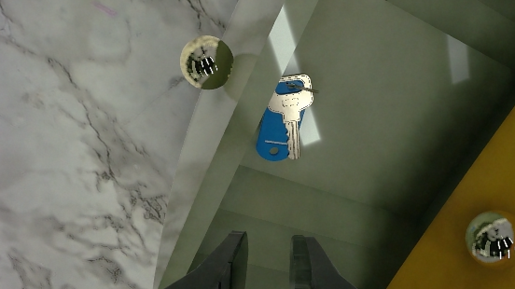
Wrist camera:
[INFO] TCP lateral offset to the surface at x=143, y=219: 9 centimetres to the left
[INFO] the surface at x=479, y=193 left/right of gripper: right
[INFO] fingertips → the surface at x=118, y=178: 17 centimetres
